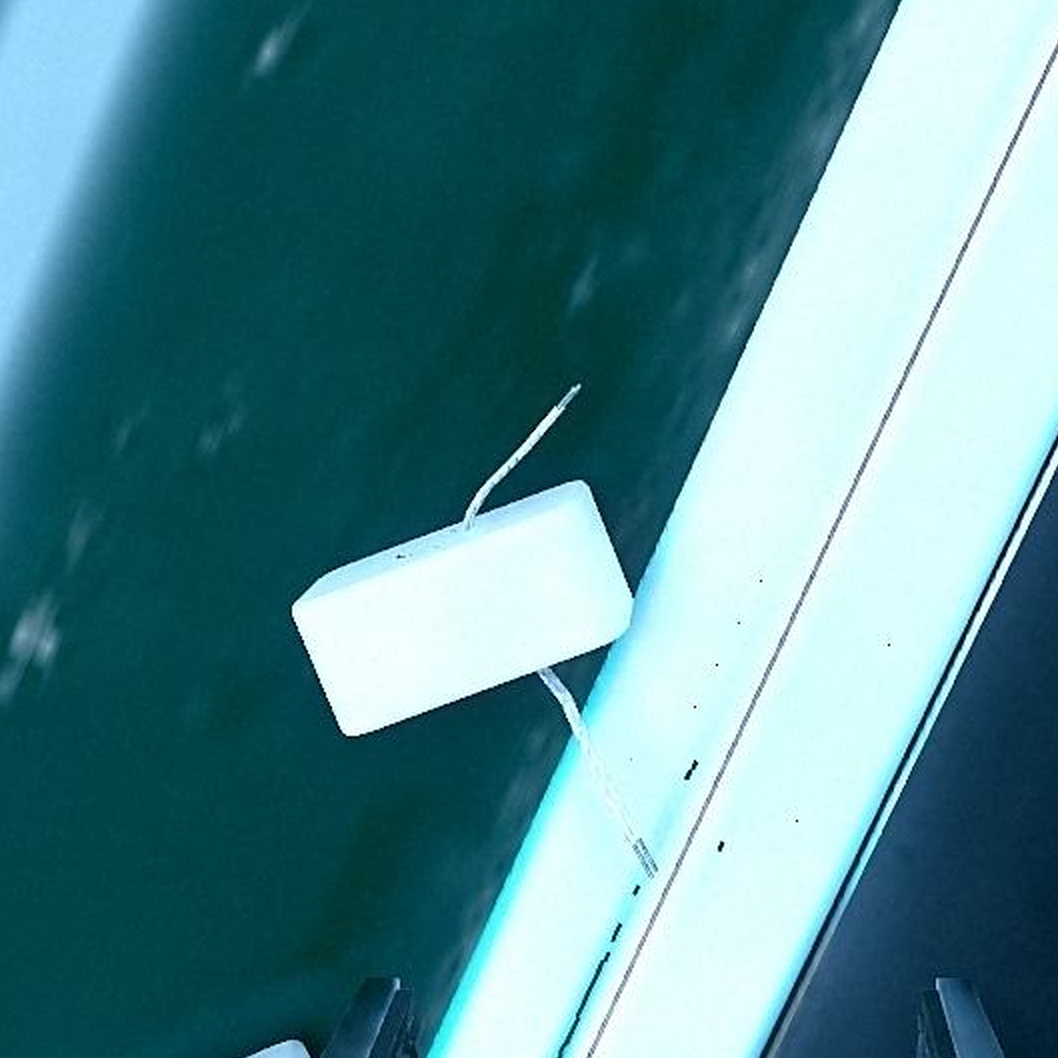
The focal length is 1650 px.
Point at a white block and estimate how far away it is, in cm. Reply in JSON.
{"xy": [489, 611], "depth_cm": 20.2}
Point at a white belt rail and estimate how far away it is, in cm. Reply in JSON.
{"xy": [971, 397], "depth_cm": 21.7}
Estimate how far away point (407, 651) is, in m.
0.20
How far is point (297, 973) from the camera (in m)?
0.23
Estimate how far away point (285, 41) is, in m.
0.21
